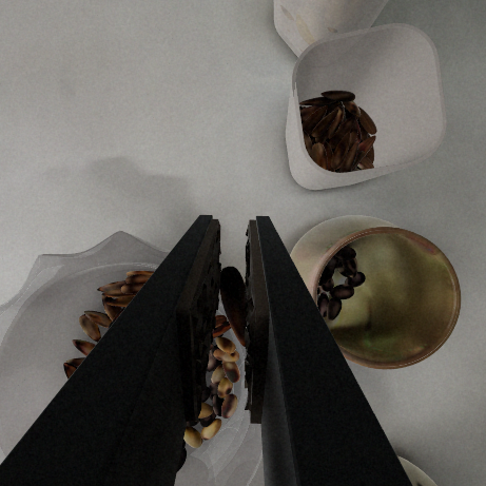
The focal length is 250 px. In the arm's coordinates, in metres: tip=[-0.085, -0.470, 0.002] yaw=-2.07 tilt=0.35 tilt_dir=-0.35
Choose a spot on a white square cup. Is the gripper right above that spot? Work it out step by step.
White square cup: pixel (408, 113)
Spot straight below the gripper: (245, 242)
Error right in the picture ~ 0.084 m
Error up in the picture ~ 0.070 m
Picture right, in the arm's axes = (cos(yaw), sin(yaw)) = (cos(-2.07), sin(-2.07)) = (-0.479, -0.878)
Picture up, in the arm's axes = (-sin(yaw), cos(yaw)) = (0.878, -0.479)
Move = error right * picture right + error up * picture up = 0.084 * (-0.479, -0.878) + 0.070 * (0.878, -0.479) = (0.021, -0.107) m
New position = tip + move = (-0.085, -0.470) + (0.021, -0.107) = (-0.064, -0.577) m
Length of the move = sqrt(0.021**2 + (-0.107)**2) = 0.109 m
Lined up (within 0.02 m)? 0.109 >= 0.02, so no
